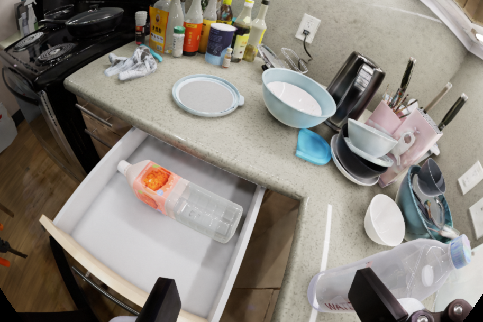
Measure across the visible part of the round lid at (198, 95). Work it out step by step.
Real span ≈ 19.1 cm
Opposite edges: (172, 95), (241, 95)
Apparent span = 241 − 172 = 69 px
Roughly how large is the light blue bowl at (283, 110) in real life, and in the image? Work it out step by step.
Real span ≈ 18.3 cm
Opposite edges: (261, 79), (327, 118)
Apparent span = √((327 − 261)² + (118 − 79)²) = 77 px
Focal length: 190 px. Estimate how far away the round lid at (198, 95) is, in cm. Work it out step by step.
Depth = focal length × real span / apparent span = 190 × 19.1 / 69 = 52.6 cm
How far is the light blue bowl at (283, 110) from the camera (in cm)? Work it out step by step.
Depth = focal length × real span / apparent span = 190 × 18.3 / 77 = 45.2 cm
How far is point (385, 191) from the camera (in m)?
0.459
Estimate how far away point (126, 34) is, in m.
0.611
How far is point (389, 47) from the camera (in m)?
0.575
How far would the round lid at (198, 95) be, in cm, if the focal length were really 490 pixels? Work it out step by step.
Depth = focal length × real span / apparent span = 490 × 19.1 / 69 = 135.6 cm
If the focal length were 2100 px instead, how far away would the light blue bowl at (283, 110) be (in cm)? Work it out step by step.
Depth = focal length × real span / apparent span = 2100 × 18.3 / 77 = 499.1 cm
